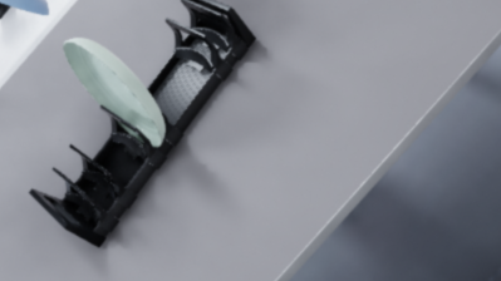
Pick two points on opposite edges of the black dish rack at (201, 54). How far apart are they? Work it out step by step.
Physical size: about 41.1 cm
Edge pixels: (61, 224), (227, 5)
Apparent size = sqrt((227 - 61)^2 + (224 - 5)^2) = 275 px
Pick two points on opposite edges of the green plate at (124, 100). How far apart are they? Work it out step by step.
Physical size: about 19.7 cm
Edge pixels: (67, 40), (164, 136)
Apparent size = sqrt((164 - 67)^2 + (136 - 40)^2) = 136 px
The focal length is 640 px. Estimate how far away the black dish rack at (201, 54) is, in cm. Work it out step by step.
Distance from the camera = focal length * physical size / apparent size = 640 * 41.1 / 275 = 95.7 cm
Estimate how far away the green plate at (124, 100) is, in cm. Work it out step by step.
Distance from the camera = focal length * physical size / apparent size = 640 * 19.7 / 136 = 92.7 cm
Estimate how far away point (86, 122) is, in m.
1.098
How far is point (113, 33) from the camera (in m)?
1.162
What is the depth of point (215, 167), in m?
0.913
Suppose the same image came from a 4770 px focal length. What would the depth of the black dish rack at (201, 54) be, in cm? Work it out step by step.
Distance from the camera = focal length * physical size / apparent size = 4770 * 41.1 / 275 = 712.9 cm
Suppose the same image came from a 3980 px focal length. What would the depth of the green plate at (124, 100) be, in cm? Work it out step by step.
Distance from the camera = focal length * physical size / apparent size = 3980 * 19.7 / 136 = 576.5 cm
